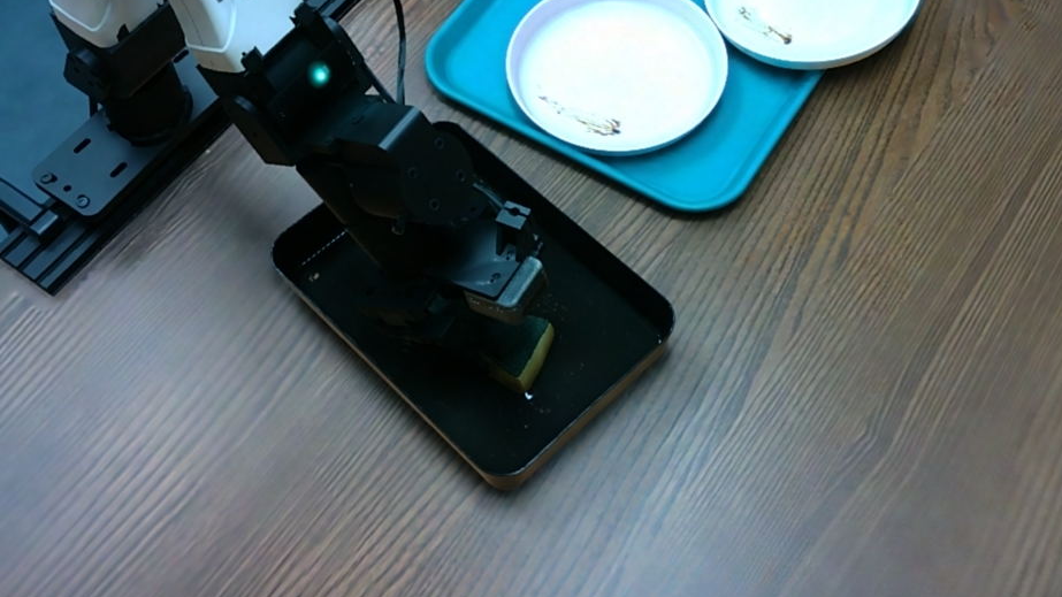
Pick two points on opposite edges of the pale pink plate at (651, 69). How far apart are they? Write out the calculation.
True size ~ 18.5 cm
Opposite edges: (506, 67), (726, 67)
Size in pixels = 726 - 506 = 220 px
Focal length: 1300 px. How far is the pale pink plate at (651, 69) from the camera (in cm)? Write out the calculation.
Depth = focal length * true size / size in pixels = 1300 * 18.5 / 220 = 109.3 cm
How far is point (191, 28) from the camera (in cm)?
77.8
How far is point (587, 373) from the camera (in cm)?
95.7
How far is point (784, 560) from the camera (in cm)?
89.0
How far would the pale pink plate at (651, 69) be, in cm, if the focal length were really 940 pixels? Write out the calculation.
Depth = focal length * true size / size in pixels = 940 * 18.5 / 220 = 79.0 cm
